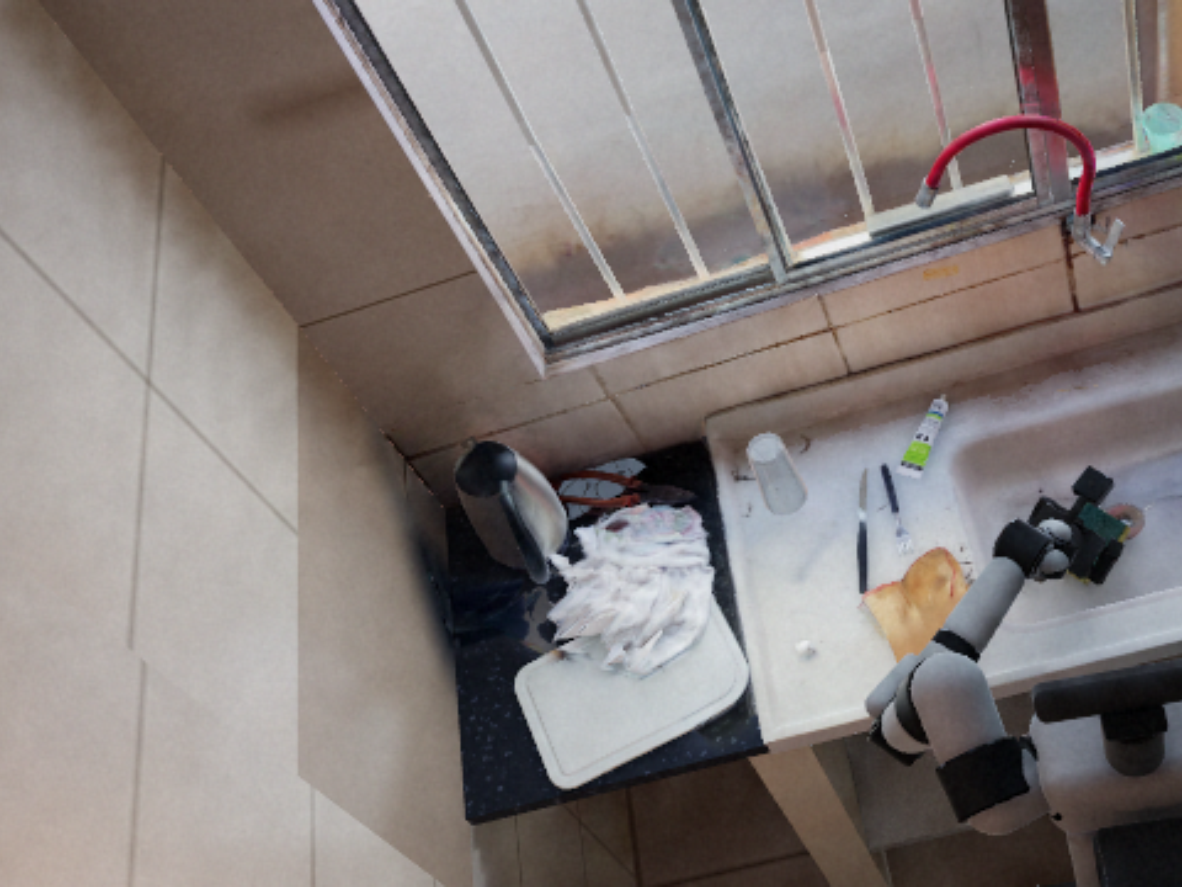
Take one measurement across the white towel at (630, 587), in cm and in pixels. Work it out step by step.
Real size ≈ 24.7 cm
Edge pixels: (627, 667), (634, 507)
Size in the image = √((634 − 627)² + (667 − 507)²) = 160 px
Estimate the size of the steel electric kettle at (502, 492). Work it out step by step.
Real size ≈ 22.9 cm
Edge pixels: (466, 438), (548, 561)
Size in the image = √((548 − 466)² + (561 − 438)²) = 148 px
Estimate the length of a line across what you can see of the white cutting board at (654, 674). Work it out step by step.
Real size ≈ 32.0 cm
Edge pixels: (532, 734), (733, 636)
Size in the image = √((733 − 532)² + (734 − 636)²) = 224 px
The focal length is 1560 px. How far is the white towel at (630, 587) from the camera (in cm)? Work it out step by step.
Depth = focal length × real size ÷ size in the image = 1560 × 24.7 ÷ 160 = 240.8 cm
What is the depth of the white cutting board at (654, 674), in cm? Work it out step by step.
Depth = focal length × real size ÷ size in the image = 1560 × 32.0 ÷ 224 = 222.9 cm
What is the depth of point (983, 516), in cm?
233.3
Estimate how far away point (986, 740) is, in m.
1.653
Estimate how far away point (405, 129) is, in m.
1.863
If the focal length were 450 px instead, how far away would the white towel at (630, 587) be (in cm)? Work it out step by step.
Depth = focal length × real size ÷ size in the image = 450 × 24.7 ÷ 160 = 69.5 cm
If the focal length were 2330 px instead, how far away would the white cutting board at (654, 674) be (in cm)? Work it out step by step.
Depth = focal length × real size ÷ size in the image = 2330 × 32.0 ÷ 224 = 332.9 cm
